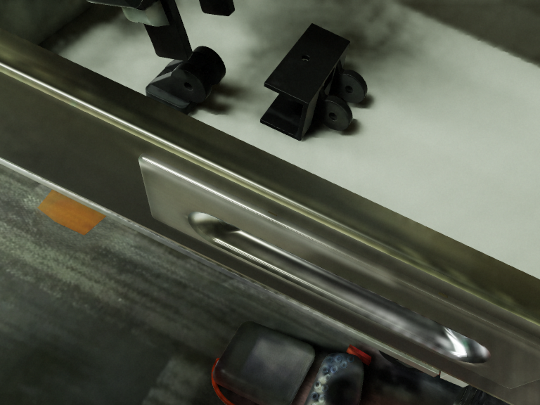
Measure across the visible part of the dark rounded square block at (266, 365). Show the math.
Actual size ~ 16.7 cm
Opposite edges: (227, 345), (301, 383)
Size in pixels = sqrt((301 - 227)**2 + (383 - 345)**2) = 83 px
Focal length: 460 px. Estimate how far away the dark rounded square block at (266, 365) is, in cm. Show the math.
Distance = focal length * actual size / size in pixels = 460 * 16.7 / 83 = 92.6 cm
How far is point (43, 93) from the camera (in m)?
0.19
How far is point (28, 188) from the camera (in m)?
1.08
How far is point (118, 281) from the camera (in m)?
1.01
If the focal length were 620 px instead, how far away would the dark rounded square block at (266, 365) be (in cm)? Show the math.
Distance = focal length * actual size / size in pixels = 620 * 16.7 / 83 = 124.7 cm
